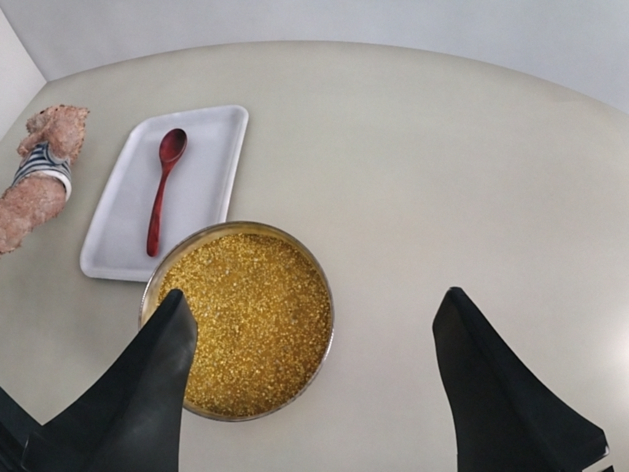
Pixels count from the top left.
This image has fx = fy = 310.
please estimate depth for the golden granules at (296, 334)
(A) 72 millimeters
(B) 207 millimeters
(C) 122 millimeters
(B) 207 millimeters
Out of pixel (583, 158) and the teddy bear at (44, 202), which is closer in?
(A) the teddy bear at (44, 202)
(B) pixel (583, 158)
(A) the teddy bear at (44, 202)
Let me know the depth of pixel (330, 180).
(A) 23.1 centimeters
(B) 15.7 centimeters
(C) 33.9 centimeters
(C) 33.9 centimeters
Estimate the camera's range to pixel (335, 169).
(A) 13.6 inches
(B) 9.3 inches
(A) 13.6 inches
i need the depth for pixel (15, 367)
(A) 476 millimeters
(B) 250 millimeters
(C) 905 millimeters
(B) 250 millimeters
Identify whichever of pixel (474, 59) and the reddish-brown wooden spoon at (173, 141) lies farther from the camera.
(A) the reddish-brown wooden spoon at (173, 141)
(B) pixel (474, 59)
(B) pixel (474, 59)
